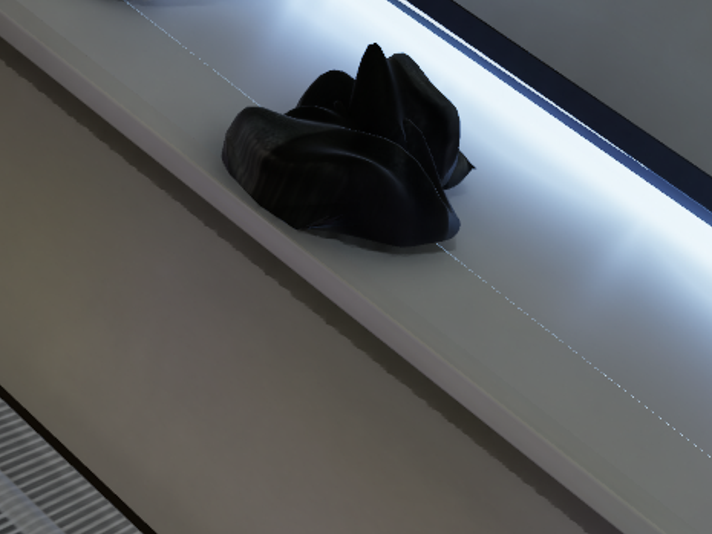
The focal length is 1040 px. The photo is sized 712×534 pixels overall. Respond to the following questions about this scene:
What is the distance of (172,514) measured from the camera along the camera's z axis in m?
0.503

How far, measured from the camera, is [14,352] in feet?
1.763

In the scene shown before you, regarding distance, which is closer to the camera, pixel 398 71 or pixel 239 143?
pixel 239 143

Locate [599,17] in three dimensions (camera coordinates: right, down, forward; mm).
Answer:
(176, -180, 739)

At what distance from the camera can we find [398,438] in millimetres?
435

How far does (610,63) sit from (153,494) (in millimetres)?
445

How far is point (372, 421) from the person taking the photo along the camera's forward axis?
440 mm

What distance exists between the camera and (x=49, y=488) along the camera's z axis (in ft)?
1.638

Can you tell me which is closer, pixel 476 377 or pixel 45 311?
pixel 476 377

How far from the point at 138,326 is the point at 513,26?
0.412 meters

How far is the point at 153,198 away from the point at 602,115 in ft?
1.270

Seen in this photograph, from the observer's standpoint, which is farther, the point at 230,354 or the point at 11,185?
the point at 11,185

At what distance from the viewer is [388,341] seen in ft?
1.338

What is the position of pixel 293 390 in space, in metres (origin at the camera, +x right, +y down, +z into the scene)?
(-0.027, 0.054, 0.457)

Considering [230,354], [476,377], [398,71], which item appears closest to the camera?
[476,377]

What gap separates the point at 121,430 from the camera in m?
0.510

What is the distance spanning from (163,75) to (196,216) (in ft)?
0.274

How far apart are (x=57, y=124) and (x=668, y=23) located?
43.1 cm

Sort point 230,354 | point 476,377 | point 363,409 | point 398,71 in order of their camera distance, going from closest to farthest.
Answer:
point 476,377
point 363,409
point 230,354
point 398,71

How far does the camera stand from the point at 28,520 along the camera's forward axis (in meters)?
0.475

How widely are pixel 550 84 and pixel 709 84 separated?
11.6 cm

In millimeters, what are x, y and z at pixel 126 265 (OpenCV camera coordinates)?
(-106, -1, 492)

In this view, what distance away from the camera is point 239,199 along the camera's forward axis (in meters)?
0.432
